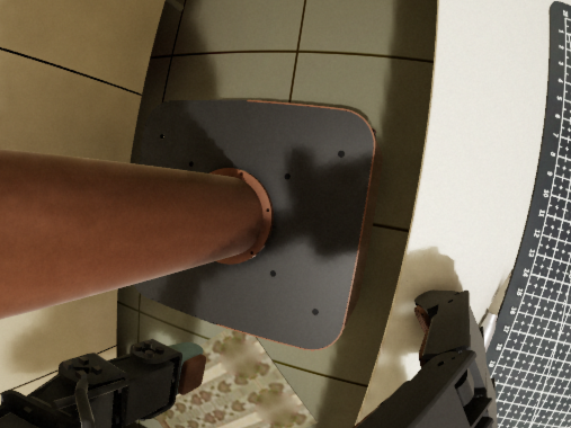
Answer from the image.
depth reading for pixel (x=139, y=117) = 112.7cm
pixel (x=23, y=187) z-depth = 22.3cm
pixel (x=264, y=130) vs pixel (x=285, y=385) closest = pixel (x=264, y=130)
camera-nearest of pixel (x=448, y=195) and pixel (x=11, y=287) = pixel (x=448, y=195)
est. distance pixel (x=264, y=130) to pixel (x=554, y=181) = 57.8cm
